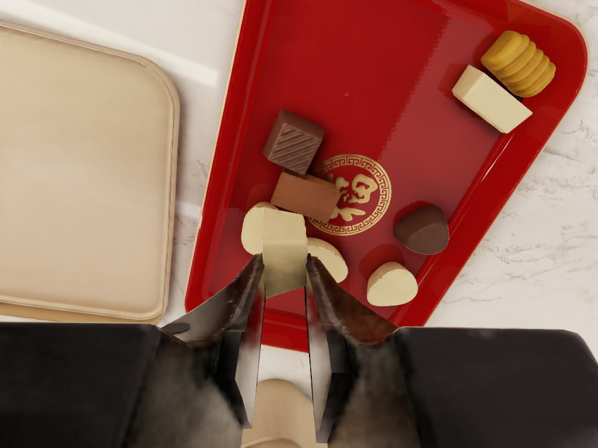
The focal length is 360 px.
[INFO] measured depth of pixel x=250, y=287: 11 cm
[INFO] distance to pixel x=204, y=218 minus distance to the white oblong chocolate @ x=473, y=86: 3 cm
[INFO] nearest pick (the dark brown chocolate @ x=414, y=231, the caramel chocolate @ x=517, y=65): The caramel chocolate
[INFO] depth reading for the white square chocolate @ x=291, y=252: 13 cm
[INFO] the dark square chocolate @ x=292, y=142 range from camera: 19 cm
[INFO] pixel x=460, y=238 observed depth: 23 cm
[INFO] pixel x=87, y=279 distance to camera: 25 cm
